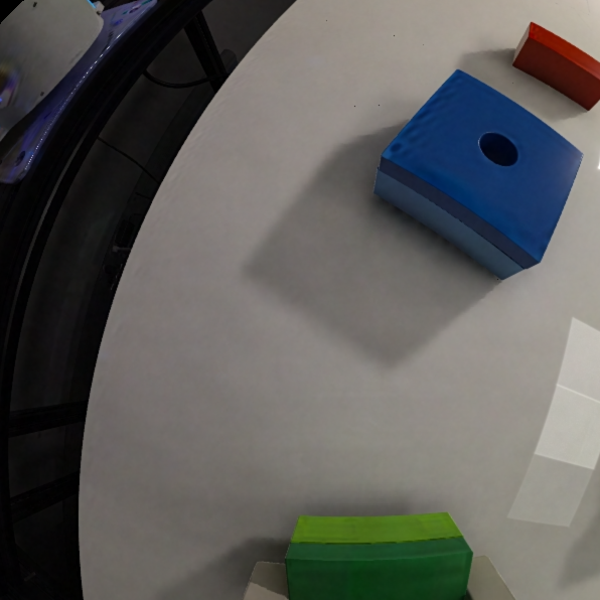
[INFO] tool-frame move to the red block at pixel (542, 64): Right 109 mm; up 267 mm; forward 8 mm.
